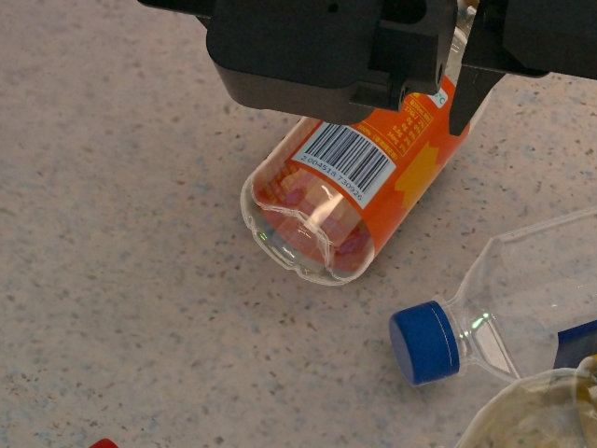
The depth at the spot at column 23, row 175 is 0.695 m.
In this image, the depth of the spot at column 65, row 140 is roughly 0.706 m.
Taking depth into account, the spot at column 290, row 64 and the spot at column 496, row 126 are 0.269 m apart.
For the spot at column 290, row 64 versus the spot at column 145, row 86, the deeper object is the spot at column 145, row 86.
Measured from the camera, the spot at column 270, row 18 is 0.458 m away.
The spot at column 496, row 126 is at a depth of 0.707 m.
From the spot at column 402, row 158 to the spot at column 270, row 18 it is 0.187 m.
The distance from the camera to the spot at column 402, row 158 comes out to 0.636 m.
